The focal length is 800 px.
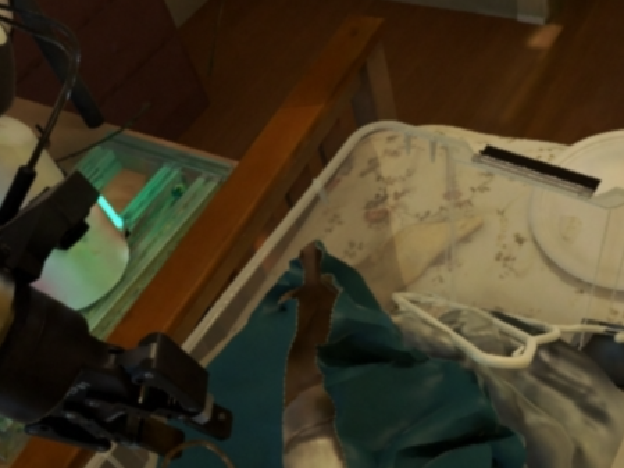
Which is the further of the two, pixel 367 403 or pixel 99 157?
pixel 99 157

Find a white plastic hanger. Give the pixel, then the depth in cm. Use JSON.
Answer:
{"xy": [527, 356], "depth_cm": 60.2}

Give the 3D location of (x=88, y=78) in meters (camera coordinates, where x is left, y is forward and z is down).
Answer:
(0.621, 2.308, -0.431)

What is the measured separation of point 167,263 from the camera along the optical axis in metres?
0.989

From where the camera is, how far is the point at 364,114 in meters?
1.297

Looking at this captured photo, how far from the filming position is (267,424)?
62.5cm

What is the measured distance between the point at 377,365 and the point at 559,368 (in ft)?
0.796

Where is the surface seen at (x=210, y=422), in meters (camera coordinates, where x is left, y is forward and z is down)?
(0.069, 0.546, 0.130)

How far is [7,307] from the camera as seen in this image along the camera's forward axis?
45.0 cm

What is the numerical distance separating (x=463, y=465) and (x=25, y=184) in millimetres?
349

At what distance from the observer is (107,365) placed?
48.8 centimetres

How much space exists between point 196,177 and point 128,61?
1.375 meters

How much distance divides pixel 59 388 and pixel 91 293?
1.844ft

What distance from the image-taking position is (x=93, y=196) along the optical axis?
0.512 meters

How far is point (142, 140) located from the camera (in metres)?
1.239

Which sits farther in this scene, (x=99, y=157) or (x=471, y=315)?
(x=99, y=157)

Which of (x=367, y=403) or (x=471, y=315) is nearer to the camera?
(x=367, y=403)

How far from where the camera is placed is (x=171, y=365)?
0.490m
